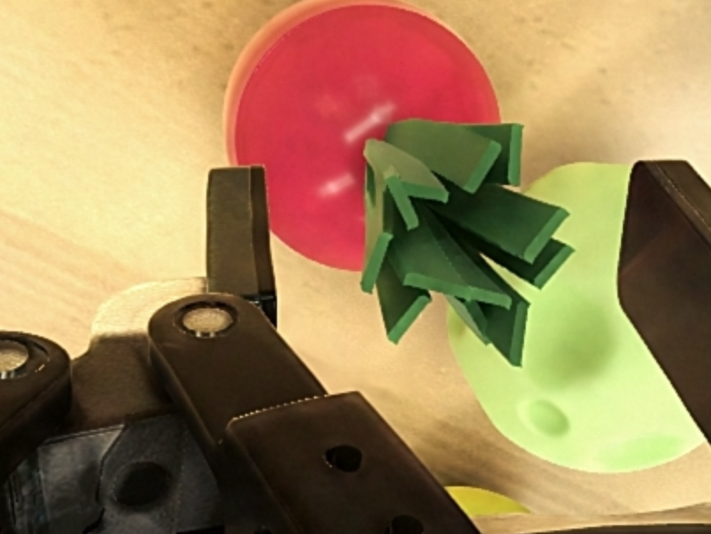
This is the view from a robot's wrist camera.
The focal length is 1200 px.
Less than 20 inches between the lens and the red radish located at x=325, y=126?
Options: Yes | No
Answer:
Yes
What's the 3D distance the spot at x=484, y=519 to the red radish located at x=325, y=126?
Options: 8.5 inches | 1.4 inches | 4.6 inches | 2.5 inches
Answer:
4.6 inches
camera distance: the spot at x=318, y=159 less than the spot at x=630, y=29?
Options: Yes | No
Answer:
Yes
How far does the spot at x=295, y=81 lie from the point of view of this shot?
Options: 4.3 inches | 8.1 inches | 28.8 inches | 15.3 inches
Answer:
8.1 inches
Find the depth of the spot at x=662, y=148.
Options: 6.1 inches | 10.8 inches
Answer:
10.8 inches
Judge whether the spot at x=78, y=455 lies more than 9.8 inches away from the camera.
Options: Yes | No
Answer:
No
